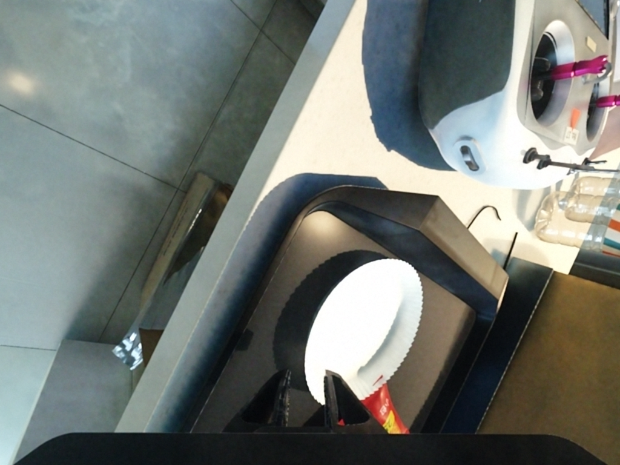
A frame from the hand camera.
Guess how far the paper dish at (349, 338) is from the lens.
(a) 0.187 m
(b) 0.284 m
(a)
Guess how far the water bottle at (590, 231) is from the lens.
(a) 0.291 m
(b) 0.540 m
(a)
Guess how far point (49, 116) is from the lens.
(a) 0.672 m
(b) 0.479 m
(a)
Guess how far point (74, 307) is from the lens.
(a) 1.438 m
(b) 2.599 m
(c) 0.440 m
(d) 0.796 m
(d)
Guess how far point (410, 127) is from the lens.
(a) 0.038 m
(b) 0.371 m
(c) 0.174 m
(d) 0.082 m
(c)
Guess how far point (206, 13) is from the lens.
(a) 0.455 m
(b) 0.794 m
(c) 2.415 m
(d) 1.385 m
(b)
